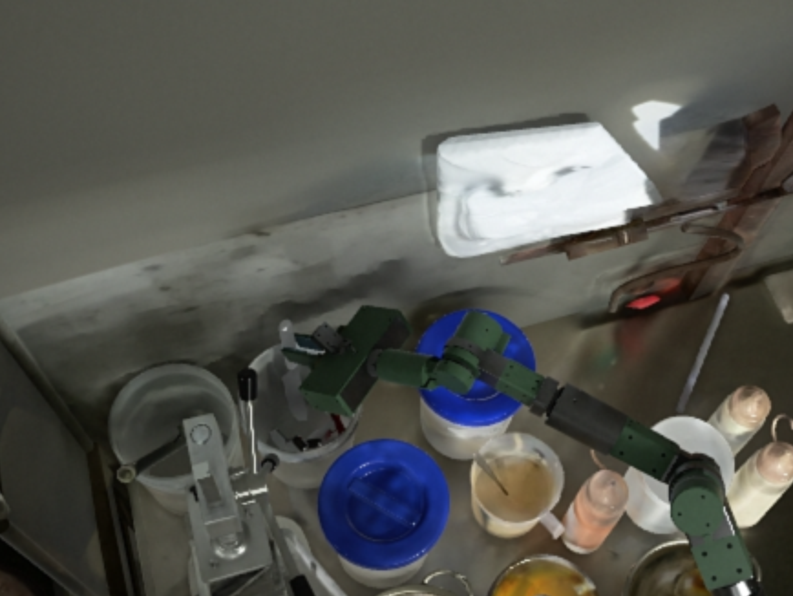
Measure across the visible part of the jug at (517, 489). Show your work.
True size ~ 17.0 cm
Edge pixels: (517, 431), (517, 537)
Size in the image = 537 - 431 = 106 px
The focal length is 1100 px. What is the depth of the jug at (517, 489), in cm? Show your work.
Depth = focal length * true size / size in the image = 1100 * 17.0 / 106 = 176.4 cm
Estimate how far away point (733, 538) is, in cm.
133.1
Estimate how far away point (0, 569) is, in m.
1.559
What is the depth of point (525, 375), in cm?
138.1
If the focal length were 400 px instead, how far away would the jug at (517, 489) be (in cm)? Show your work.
Depth = focal length * true size / size in the image = 400 * 17.0 / 106 = 64.2 cm
